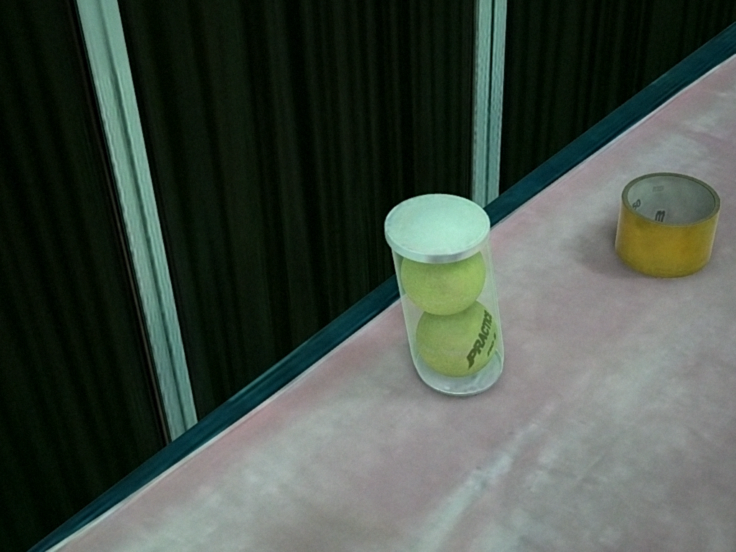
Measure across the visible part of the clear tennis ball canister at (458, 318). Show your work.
Actual size ≈ 7.2 cm
Edge pixels: (406, 325), (498, 313)
Apparent size = √((498 − 406)² + (325 − 313)²) = 93 px
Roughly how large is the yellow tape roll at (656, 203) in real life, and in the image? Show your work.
Actual size ≈ 8.3 cm
Edge pixels: (618, 218), (715, 232)
Apparent size = √((715 − 618)² + (232 − 218)²) = 98 px
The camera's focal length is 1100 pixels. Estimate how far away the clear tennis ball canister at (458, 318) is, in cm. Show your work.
Depth = focal length × actual size / apparent size = 1100 × 7.2 / 93 = 85.2 cm
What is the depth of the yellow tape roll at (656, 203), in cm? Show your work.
Depth = focal length × actual size / apparent size = 1100 × 8.3 / 98 = 93.2 cm
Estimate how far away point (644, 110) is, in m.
1.21
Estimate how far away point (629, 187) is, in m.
0.99
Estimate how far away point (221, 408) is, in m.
0.88
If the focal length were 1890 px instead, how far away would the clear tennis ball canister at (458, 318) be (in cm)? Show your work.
Depth = focal length × actual size / apparent size = 1890 × 7.2 / 93 = 146.3 cm
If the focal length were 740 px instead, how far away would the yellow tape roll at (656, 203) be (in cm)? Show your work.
Depth = focal length × actual size / apparent size = 740 × 8.3 / 98 = 62.7 cm
